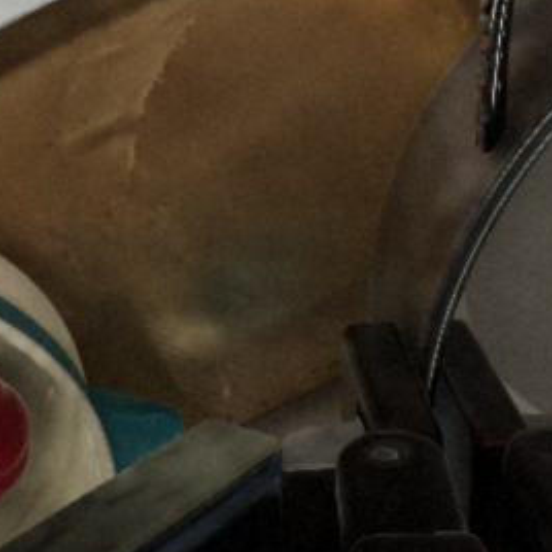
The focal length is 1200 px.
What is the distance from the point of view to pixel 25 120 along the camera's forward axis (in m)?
0.320

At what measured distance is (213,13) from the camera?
1.023ft

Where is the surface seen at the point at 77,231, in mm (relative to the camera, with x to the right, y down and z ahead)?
(-55, -12, 337)

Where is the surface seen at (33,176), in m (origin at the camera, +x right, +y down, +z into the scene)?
(-0.065, -0.027, 0.327)

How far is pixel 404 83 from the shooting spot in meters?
0.329

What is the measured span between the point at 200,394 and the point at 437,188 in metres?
0.210

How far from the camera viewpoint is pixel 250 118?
0.326 m

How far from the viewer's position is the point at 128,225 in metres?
0.339

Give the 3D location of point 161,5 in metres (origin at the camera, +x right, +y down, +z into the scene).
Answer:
(-0.029, -0.069, 0.310)

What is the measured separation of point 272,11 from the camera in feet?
1.031

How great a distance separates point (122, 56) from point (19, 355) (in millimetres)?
90

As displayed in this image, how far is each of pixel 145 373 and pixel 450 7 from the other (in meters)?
0.137

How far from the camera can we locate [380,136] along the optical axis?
335 mm

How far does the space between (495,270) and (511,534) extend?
0.304 feet

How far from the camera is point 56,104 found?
0.320m

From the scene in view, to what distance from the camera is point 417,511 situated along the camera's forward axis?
0.113 metres
